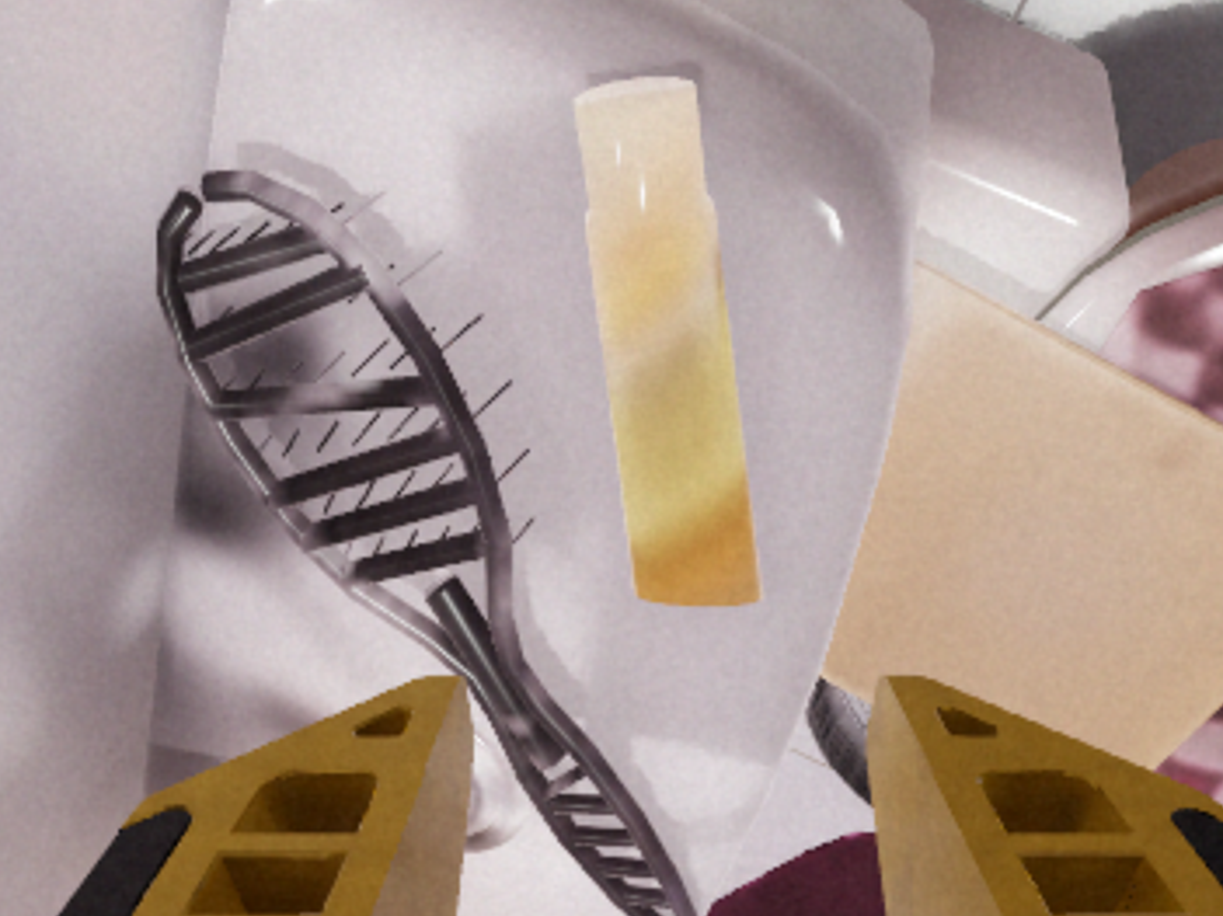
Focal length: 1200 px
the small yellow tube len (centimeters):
10.6
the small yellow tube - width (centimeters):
2.4
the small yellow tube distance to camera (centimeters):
20.4
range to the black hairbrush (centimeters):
27.4
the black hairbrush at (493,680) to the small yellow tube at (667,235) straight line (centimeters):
11.4
